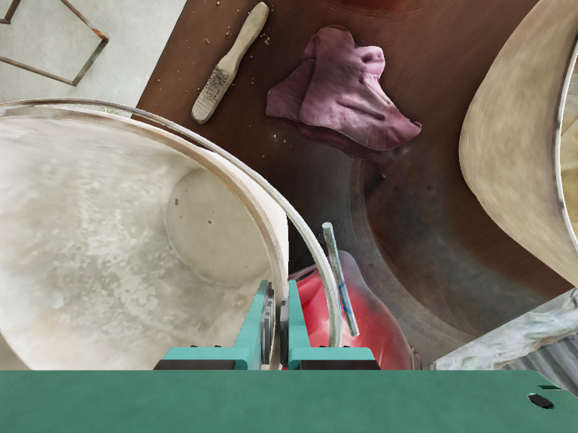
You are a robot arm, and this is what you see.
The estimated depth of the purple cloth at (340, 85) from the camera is 393 mm.
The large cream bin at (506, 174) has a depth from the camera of 206 mm.
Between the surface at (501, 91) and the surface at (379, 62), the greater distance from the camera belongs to the surface at (379, 62).
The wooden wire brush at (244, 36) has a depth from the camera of 427 mm.
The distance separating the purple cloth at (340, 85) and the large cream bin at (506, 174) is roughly 265 mm.
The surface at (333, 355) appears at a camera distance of 82 mm.
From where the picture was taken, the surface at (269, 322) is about 120 mm away.
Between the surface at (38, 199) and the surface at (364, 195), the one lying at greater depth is the surface at (364, 195).
